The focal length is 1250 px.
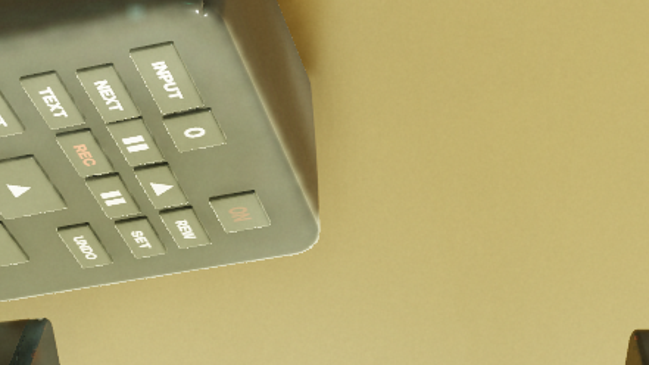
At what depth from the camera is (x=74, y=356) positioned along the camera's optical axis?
0.881 feet

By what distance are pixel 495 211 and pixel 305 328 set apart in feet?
0.173

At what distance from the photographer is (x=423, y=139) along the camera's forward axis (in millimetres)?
215

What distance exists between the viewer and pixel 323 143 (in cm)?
21.6

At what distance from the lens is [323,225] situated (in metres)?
0.234

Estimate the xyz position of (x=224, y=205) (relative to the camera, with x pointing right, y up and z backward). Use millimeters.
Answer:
(-14, -3, -181)

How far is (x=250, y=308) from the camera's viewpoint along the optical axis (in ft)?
0.837

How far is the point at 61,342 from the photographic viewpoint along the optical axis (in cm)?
26.4

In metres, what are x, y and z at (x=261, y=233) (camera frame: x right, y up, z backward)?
(-0.009, -0.008, -0.187)

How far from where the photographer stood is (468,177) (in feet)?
0.733

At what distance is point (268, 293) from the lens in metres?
0.251

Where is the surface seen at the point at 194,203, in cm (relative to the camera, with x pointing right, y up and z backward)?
(-1.9, -0.3, -18.2)

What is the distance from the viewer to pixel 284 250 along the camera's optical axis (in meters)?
0.191
